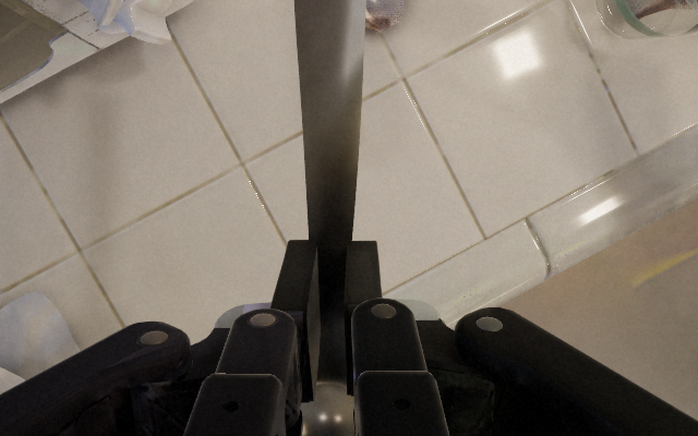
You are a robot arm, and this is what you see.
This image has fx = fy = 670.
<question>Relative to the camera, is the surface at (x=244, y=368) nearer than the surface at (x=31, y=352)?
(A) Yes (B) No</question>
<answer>(A) Yes</answer>
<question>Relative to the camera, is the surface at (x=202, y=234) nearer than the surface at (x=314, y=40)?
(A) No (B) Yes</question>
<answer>(A) No</answer>
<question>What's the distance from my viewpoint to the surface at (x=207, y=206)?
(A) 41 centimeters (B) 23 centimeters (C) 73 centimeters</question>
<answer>(A) 41 centimeters</answer>
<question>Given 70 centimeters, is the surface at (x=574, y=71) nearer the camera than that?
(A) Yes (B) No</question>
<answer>(A) Yes</answer>
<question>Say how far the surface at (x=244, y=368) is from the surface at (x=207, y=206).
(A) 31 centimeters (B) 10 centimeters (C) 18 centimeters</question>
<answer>(A) 31 centimeters</answer>
